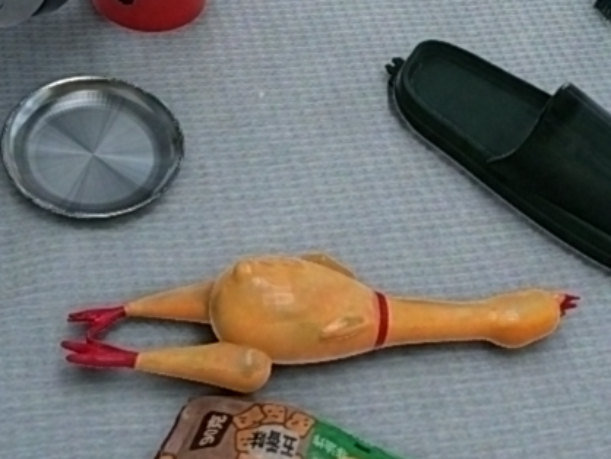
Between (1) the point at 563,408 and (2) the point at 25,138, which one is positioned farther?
(2) the point at 25,138

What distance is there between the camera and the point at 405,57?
2.991 ft

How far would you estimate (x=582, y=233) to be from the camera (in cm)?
79.9

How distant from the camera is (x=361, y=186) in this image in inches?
32.26

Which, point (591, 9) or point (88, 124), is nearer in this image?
point (88, 124)

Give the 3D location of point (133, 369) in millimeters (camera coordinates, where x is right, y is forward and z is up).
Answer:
(-112, 697, -90)

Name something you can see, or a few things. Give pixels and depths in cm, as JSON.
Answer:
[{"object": "dark green slipper", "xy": [519, 152], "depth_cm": 79.0}, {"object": "yellow rubber chicken", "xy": [274, 290], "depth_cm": 66.9}, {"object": "steel dish", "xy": [123, 157], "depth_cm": 79.4}]

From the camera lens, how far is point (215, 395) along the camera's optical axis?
696 millimetres

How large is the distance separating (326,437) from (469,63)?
36.9cm

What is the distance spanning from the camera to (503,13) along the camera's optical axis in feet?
3.170

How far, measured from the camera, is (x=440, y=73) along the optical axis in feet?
2.885

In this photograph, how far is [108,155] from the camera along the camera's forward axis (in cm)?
79.2

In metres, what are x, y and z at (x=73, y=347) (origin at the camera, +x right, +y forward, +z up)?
(-0.146, 0.670, -0.073)

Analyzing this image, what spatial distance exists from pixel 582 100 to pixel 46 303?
41.6cm

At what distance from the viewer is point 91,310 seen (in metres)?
0.698

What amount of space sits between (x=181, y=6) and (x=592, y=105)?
1.101 ft

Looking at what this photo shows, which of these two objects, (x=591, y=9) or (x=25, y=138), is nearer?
(x=25, y=138)

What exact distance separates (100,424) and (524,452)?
270 mm
